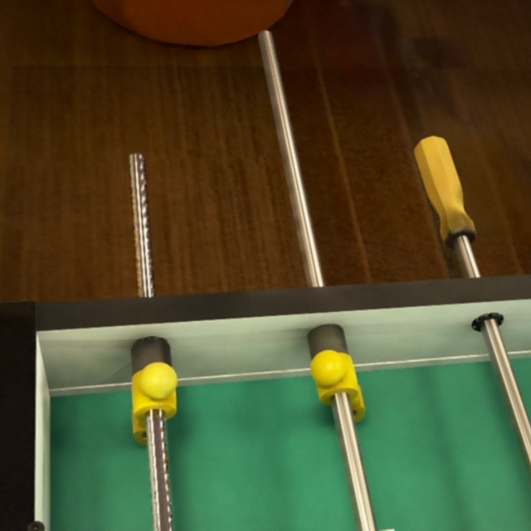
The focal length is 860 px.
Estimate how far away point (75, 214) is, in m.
1.76
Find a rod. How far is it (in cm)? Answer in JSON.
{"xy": [338, 387], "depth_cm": 69.0}
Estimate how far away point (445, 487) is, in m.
0.75
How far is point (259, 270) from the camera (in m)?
1.75
